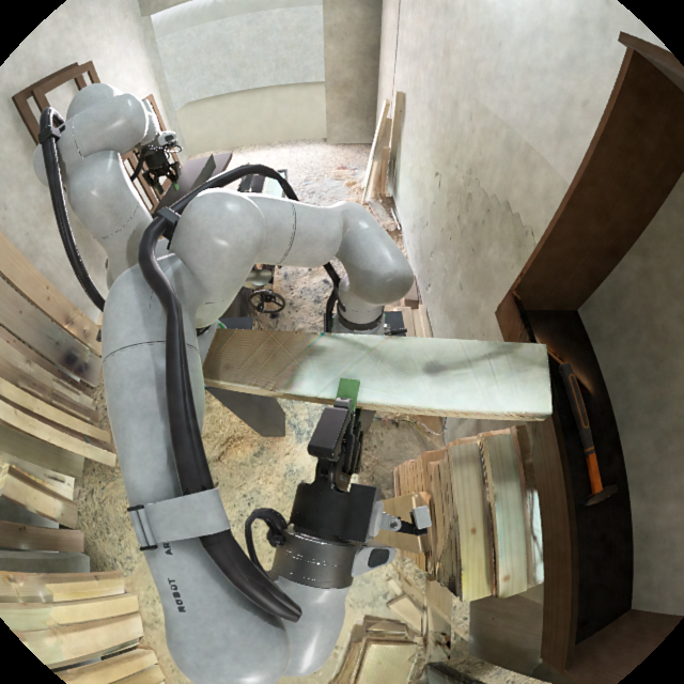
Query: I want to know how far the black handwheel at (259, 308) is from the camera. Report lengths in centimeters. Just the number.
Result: 119.5
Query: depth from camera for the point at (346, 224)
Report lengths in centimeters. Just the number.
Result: 52.9
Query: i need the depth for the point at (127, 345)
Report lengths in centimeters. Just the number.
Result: 22.3
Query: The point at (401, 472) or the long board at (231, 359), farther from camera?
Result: point at (401, 472)
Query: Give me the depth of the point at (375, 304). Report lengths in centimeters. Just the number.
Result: 54.5
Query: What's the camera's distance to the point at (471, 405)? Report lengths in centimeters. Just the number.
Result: 30.2
